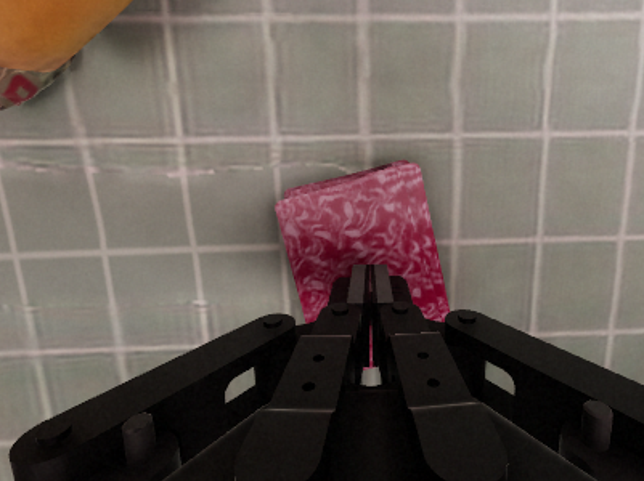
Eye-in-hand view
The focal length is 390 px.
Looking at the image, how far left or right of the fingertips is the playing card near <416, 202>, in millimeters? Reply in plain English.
Compared with the fingertips, the playing card near <416, 202> sits off to the side by 20 millimeters right.
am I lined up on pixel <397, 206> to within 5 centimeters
Yes.
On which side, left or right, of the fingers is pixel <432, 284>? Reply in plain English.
Relative to the end effector, pixel <432, 284> falls on the right.
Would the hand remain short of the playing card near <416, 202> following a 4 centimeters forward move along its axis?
No.
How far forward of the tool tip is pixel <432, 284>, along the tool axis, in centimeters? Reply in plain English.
Counting only the direction the gripper points, pixel <432, 284> is ahead of the jaw tips by 1.8 centimeters.
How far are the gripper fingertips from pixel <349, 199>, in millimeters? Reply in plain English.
Pixel <349, 199> is located 39 millimeters from the end effector's fingertips.
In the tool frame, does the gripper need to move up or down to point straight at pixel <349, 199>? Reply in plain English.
To aim directly at pixel <349, 199>, the end effector must shift, in its own frame, up.
